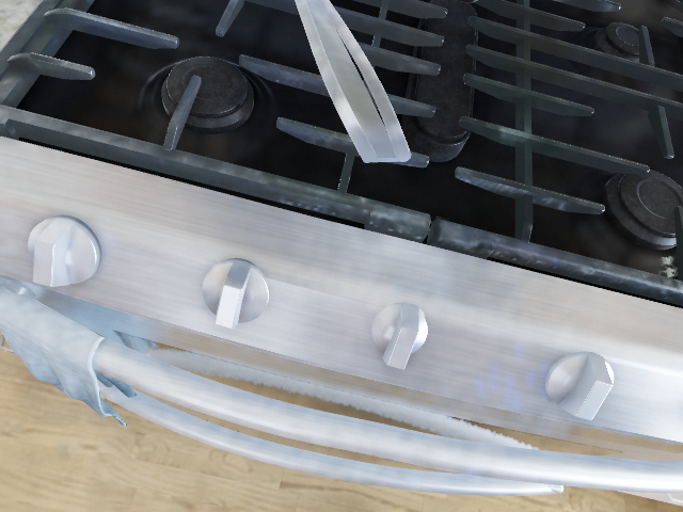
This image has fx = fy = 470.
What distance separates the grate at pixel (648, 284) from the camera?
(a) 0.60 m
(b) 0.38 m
(b) 0.38 m
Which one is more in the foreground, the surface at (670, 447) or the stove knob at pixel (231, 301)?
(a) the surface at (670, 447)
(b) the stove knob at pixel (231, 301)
(b) the stove knob at pixel (231, 301)
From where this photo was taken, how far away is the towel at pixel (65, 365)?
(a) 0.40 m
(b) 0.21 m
(a) 0.40 m
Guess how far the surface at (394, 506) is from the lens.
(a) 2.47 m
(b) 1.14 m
(b) 1.14 m
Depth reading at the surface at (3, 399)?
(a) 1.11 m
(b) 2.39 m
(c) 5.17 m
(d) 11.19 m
(a) 1.11 m
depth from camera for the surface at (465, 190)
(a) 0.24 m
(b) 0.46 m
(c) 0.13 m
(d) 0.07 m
(b) 0.46 m
